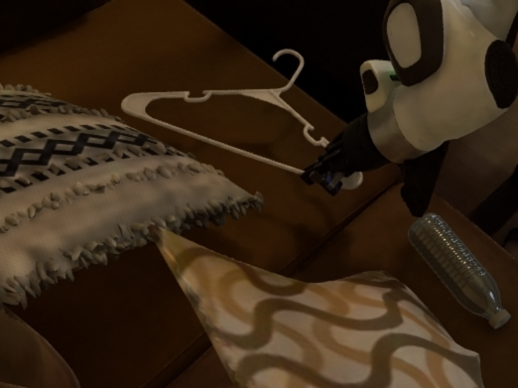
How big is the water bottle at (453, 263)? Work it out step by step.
True span: about 20.2 cm
Opposite edges: (416, 219), (504, 324)
Span in pixels = sqrt((504 - 416)^2 + (324 - 219)^2) = 137 px
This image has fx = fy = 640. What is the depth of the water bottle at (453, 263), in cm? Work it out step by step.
Distance = focal length * true span / span in pixels = 640 * 20.2 / 137 = 94.4 cm
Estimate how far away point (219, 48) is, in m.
1.214
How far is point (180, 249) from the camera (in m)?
0.645
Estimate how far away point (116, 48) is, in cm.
118.8
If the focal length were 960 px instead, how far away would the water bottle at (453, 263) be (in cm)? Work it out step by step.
Distance = focal length * true span / span in pixels = 960 * 20.2 / 137 = 141.5 cm
